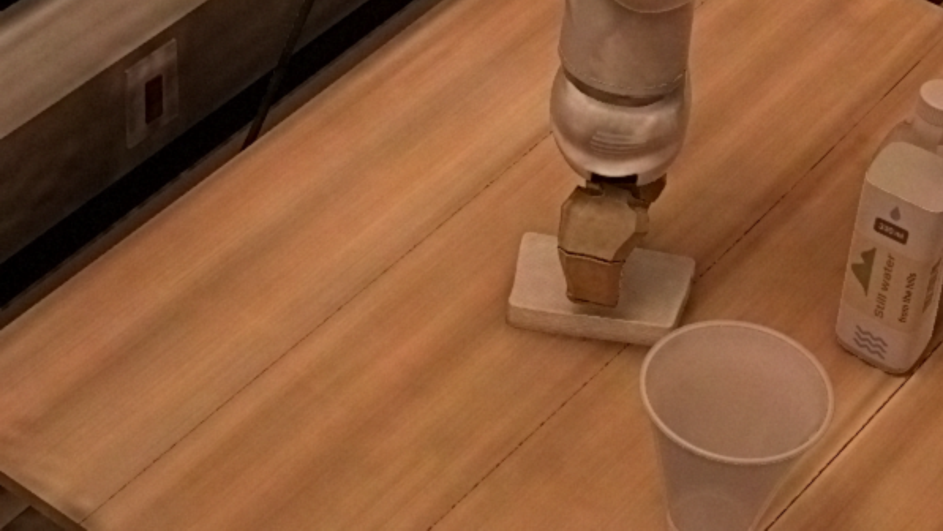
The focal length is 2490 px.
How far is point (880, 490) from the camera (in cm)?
153.8
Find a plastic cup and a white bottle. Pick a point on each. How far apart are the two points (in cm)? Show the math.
Plastic cup: at (751, 403), depth ≈ 148.4 cm
White bottle: at (901, 233), depth ≈ 154.8 cm
Gap in the image plane ≈ 13.7 cm
Depth gap = 154.8 − 148.4 = 6.4 cm
Straight-line distance = √(gap in the image plane² + depth gap²) = √(13.7² + 6.4²) = 15.1 cm
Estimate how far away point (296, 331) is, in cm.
159.0
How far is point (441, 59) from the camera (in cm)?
182.3
